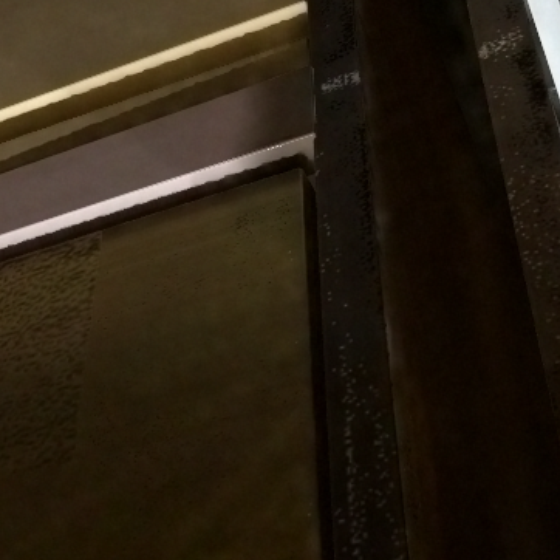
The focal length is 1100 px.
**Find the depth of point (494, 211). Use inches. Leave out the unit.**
30.2

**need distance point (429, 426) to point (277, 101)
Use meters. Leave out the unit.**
0.134

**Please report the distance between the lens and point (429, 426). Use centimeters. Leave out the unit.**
34.8

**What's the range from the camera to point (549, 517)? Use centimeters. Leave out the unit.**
59.9

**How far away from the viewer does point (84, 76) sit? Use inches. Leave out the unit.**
18.7

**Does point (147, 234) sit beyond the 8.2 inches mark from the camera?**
yes

